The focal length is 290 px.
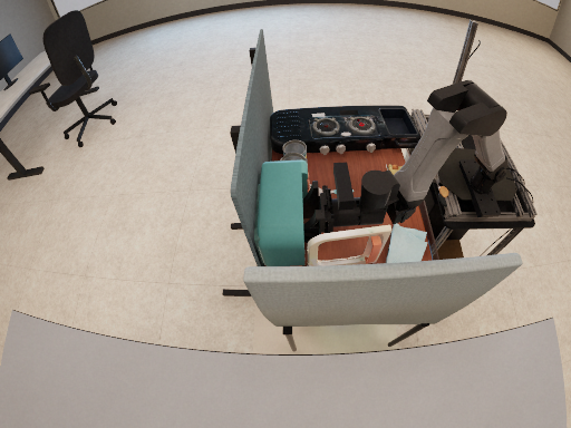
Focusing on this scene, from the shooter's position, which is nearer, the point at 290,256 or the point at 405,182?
the point at 405,182

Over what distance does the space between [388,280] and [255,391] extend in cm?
32.2

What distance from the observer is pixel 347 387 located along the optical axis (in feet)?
1.546

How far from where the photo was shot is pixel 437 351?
19.14 inches

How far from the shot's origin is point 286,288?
458 mm

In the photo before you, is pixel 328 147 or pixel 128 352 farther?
pixel 328 147

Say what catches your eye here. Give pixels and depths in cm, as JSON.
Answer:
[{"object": "teal toy microwave", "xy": [278, 195], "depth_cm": 57.9}, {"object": "dark blue toy stove", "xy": [364, 129], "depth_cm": 83.2}]

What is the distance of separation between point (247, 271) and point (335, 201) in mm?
226

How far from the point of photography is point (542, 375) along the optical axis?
403mm

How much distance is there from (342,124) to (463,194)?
16.33 inches

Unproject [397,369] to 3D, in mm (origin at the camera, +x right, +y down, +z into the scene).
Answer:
(216, 300, 479)

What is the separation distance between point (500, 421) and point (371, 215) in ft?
1.757

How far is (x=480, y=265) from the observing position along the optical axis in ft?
1.368

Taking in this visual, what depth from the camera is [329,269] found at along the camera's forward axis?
44.3 centimetres

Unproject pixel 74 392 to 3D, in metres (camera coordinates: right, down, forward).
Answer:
(-0.494, 0.418, 0.462)

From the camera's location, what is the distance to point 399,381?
464 mm

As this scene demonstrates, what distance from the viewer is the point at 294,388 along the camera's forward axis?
0.479 metres

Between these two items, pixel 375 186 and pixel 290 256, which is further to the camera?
pixel 290 256
